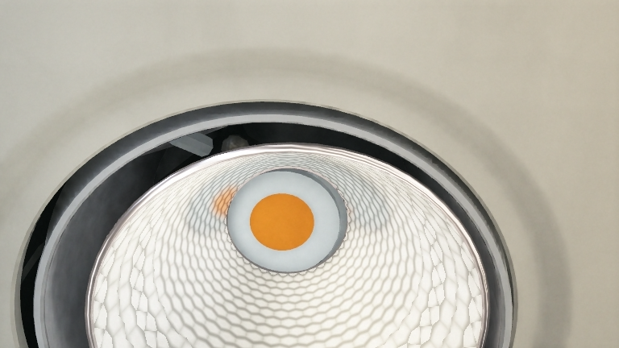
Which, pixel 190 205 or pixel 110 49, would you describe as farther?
pixel 190 205

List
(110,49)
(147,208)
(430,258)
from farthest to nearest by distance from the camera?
(430,258) > (147,208) > (110,49)

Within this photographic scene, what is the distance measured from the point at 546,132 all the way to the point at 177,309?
8.5 centimetres

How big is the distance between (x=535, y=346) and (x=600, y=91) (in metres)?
0.049

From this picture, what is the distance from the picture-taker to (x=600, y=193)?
4.23 inches

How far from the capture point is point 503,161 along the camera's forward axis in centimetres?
10.6

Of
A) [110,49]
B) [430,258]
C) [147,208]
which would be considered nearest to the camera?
[110,49]

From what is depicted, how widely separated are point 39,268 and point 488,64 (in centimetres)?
8.0

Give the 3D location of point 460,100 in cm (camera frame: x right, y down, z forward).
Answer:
(2.2, -1.1, 10.0)

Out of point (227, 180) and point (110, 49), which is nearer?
point (110, 49)

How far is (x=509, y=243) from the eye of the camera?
114 millimetres

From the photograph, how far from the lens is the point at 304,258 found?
16.5 cm

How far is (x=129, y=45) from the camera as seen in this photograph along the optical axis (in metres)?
0.095

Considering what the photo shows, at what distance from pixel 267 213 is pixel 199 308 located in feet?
0.088

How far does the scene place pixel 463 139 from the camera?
4.14 inches

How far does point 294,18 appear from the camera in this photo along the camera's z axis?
9.4 centimetres

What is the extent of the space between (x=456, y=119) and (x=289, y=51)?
27 millimetres

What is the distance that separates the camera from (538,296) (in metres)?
0.119

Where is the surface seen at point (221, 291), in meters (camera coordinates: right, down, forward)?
(-0.020, 0.027, 0.157)

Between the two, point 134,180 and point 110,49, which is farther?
point 134,180

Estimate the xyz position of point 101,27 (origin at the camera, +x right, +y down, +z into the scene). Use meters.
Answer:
(-0.028, -0.020, 0.093)

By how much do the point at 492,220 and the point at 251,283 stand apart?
2.72 inches

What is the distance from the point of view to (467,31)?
96 millimetres
